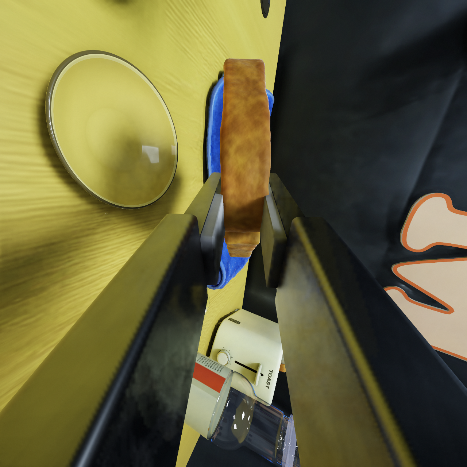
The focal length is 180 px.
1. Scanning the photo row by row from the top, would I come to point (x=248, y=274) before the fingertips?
no
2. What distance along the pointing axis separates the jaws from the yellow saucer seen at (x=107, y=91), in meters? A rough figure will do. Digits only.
0.06
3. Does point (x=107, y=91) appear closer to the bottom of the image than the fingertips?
no
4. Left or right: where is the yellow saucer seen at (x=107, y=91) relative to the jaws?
left
